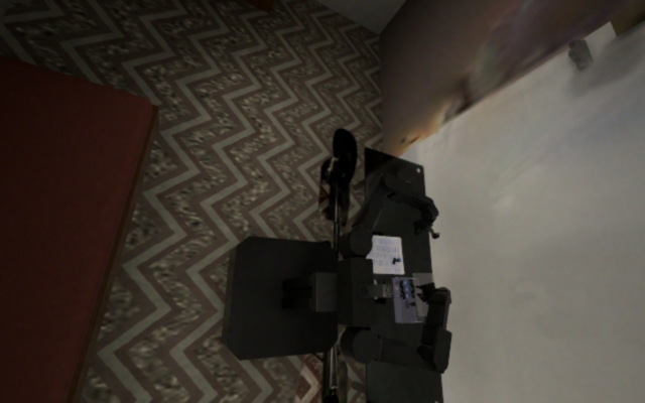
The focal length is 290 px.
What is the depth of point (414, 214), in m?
1.861
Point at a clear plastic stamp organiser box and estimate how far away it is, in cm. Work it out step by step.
Position in the image: (407, 315)
Edges: (405, 277), (409, 323)
Apparent size = sqrt((409 - 405)**2 + (323 - 277)**2) = 46 px
True size ~ 24.3 cm
Depth = focal length * true size / apparent size = 290 * 24.3 / 46 = 153.2 cm
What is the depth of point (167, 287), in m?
1.531
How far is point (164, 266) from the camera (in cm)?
155.4
